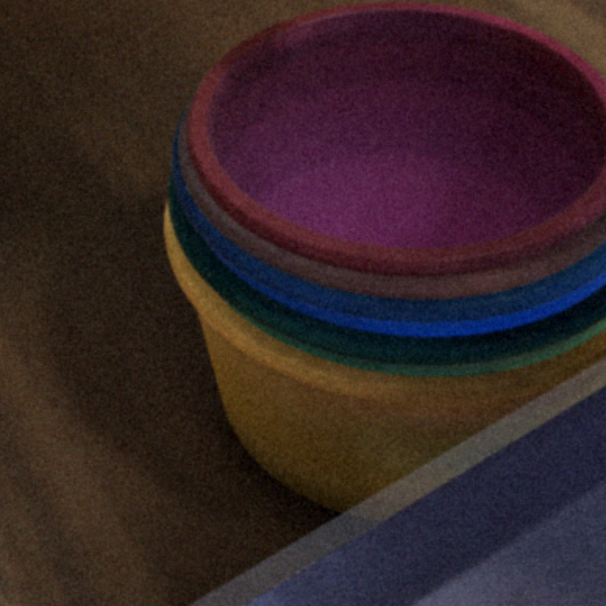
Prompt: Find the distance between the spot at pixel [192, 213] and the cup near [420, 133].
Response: 63 mm

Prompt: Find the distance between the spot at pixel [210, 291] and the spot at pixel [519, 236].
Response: 52 mm

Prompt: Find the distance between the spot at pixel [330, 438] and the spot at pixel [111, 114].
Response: 133 mm

